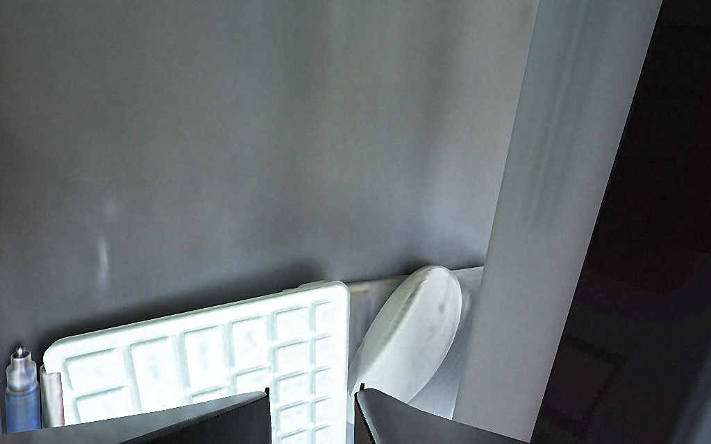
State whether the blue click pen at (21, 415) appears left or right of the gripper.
Left.

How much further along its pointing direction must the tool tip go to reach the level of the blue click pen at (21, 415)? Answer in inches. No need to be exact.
3 in.

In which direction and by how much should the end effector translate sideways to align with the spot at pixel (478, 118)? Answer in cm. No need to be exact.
8 cm right.

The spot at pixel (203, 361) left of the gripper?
Yes.

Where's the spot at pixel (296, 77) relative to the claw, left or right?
Left.

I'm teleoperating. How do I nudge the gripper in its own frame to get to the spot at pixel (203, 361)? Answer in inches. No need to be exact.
2 in left; 1 in down; 4 in forward.

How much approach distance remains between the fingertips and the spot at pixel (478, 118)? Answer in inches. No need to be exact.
7 in.

